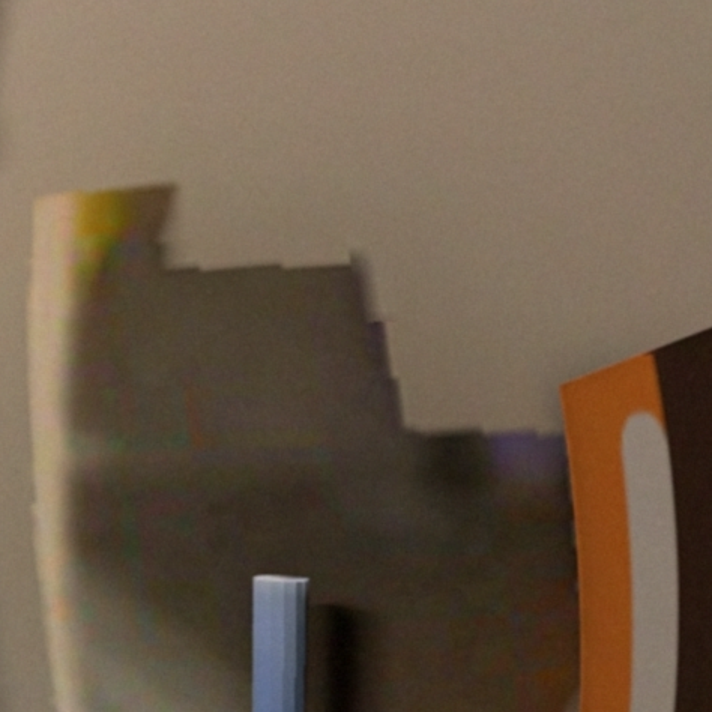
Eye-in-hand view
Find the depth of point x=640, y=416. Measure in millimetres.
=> Its depth is about 98mm.
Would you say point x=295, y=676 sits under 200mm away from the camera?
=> yes
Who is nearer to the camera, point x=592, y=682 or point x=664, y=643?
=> Point x=664, y=643, it seems.
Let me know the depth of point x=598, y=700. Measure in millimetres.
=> Around 104mm.
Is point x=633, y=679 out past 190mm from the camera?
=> no
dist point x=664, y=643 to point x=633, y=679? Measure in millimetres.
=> About 14mm.
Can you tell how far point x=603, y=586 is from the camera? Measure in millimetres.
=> 108mm from the camera.
